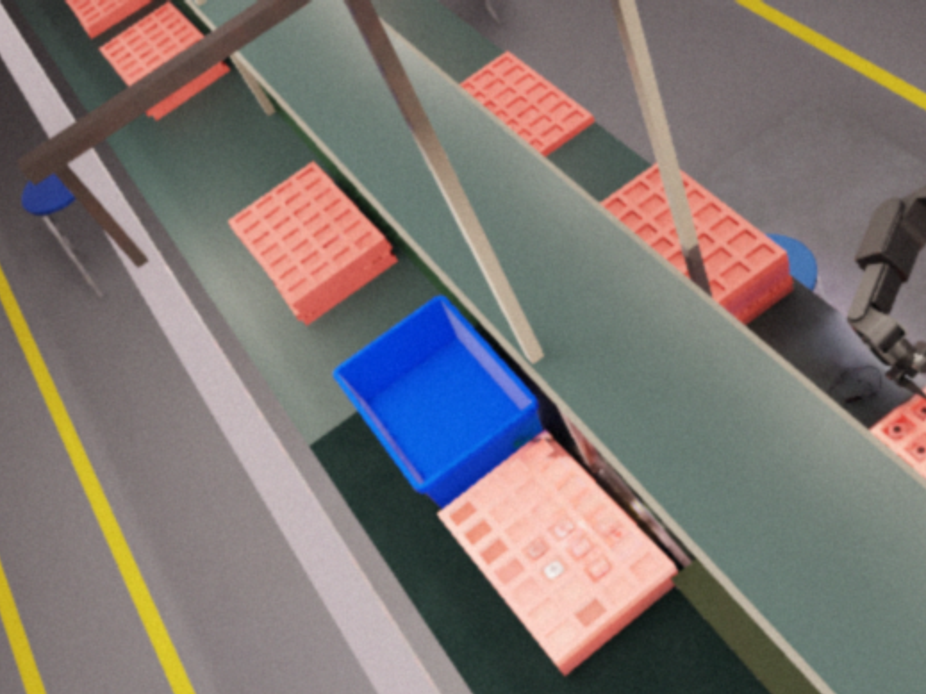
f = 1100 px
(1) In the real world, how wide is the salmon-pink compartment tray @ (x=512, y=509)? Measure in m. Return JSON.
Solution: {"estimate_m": 0.33}
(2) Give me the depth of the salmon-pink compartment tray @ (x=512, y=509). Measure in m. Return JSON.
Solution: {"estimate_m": 2.57}
